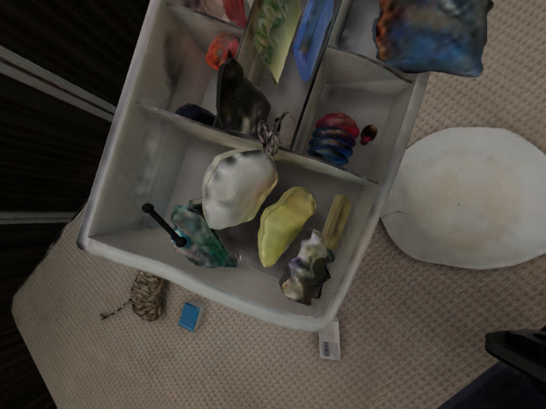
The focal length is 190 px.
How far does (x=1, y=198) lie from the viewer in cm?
54.5

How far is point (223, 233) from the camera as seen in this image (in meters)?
0.140

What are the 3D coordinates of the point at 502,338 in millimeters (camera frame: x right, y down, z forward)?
(106, 62, 89)

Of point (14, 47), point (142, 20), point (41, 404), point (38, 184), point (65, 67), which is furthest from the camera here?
point (41, 404)

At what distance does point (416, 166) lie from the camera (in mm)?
281

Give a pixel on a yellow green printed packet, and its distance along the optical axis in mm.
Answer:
[276,39], 116 mm

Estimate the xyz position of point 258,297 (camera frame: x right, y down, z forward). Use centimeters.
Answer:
(-0.8, 5.1, 10.4)

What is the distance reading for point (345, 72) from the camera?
112mm

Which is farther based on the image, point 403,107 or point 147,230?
point 147,230

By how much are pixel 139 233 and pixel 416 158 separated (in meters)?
0.346

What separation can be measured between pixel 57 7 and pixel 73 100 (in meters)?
0.153

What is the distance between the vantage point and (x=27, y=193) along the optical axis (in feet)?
1.880

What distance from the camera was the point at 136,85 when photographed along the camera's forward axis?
106 millimetres

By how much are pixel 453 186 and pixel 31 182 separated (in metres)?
0.984

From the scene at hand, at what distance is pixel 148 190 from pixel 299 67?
0.421 ft

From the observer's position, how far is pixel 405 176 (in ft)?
0.932

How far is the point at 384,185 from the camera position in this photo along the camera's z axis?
0.333 ft

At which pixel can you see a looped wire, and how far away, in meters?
(273, 130), 0.088 meters

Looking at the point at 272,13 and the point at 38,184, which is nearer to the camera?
the point at 272,13
